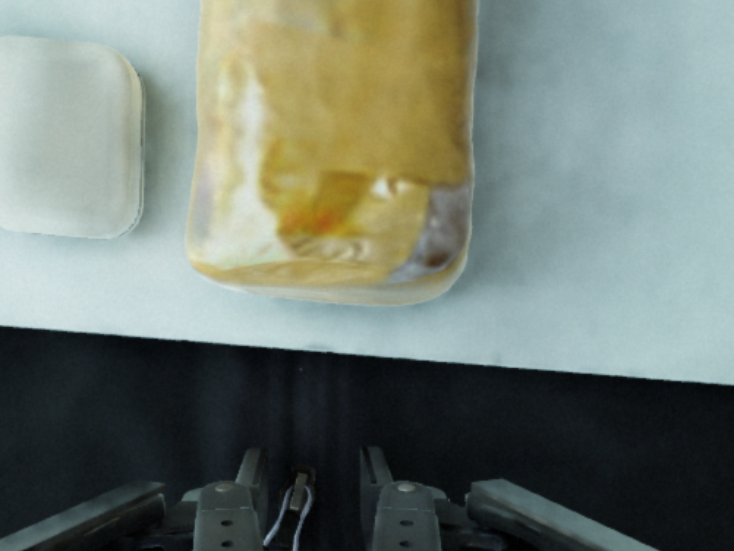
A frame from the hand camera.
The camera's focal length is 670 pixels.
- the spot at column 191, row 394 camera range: 20.7 centimeters.
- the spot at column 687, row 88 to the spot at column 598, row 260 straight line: 5.7 centimeters.
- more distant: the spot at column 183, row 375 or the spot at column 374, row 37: The spot at column 183, row 375.
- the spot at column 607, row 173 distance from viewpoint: 20.5 centimeters.
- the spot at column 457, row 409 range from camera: 22.3 centimeters.
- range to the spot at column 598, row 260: 20.5 centimeters.
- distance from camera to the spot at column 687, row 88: 20.7 centimeters.
